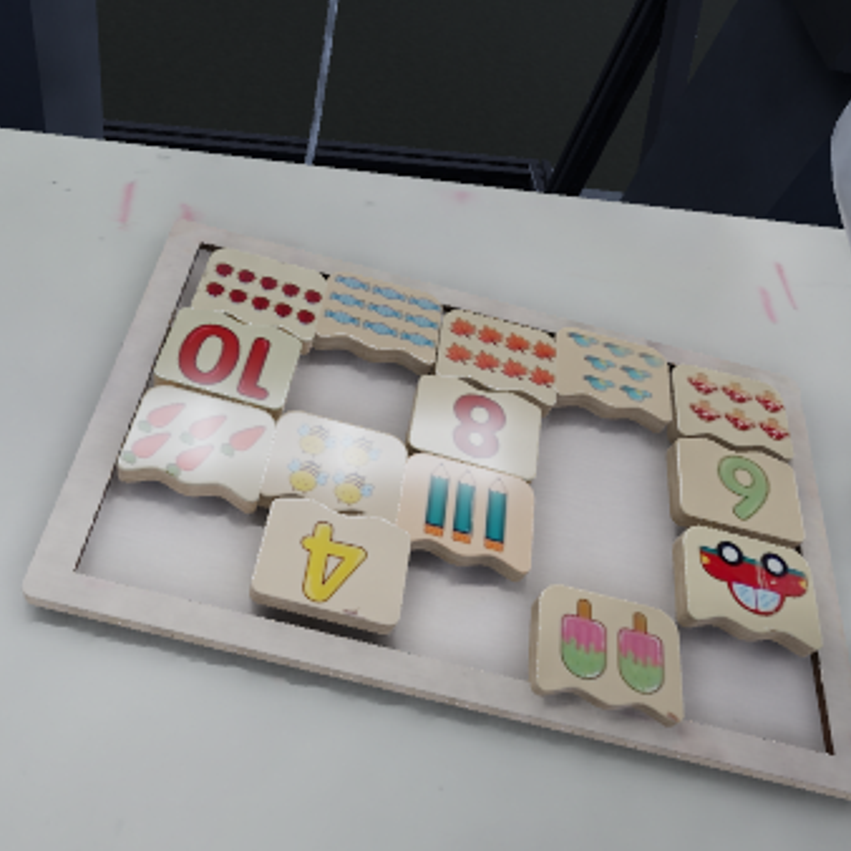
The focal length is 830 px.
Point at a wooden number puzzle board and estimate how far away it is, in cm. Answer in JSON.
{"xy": [585, 479], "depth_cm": 23.2}
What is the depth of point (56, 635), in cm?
18.6
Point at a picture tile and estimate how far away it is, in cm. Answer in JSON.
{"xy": [180, 451], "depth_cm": 20.7}
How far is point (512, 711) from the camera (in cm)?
18.9
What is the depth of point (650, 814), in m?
0.19
